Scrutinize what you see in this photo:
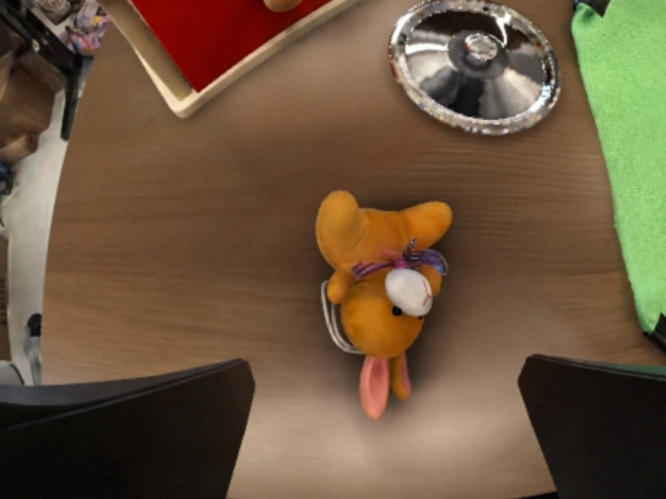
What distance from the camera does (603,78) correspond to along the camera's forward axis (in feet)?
0.555

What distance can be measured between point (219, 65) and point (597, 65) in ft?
0.703

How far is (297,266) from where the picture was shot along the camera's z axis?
0.566ft

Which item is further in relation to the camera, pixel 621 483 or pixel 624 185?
pixel 624 185

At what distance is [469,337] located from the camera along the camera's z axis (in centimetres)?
15.8

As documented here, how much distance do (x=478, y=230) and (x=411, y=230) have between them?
0.038 metres

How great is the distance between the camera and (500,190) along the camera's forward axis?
0.552 feet

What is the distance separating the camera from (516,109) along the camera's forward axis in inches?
6.81

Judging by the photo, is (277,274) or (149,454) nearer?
(149,454)

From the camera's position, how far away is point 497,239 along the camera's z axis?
6.47 inches

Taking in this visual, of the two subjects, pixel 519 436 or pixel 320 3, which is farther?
pixel 320 3

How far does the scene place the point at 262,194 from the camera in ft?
0.593

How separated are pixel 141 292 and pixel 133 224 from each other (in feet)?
0.119

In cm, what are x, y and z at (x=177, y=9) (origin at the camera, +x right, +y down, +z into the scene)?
(-6.7, -9.8, 13.0)

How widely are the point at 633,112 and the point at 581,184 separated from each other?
0.066 meters

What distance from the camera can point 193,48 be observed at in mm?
156

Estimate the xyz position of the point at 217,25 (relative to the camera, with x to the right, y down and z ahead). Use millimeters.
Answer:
(-55, -103, 153)

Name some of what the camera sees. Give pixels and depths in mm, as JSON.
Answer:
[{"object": "orange toy", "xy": [382, 274], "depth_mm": 146}, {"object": "pot lid", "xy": [471, 75], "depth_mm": 175}]
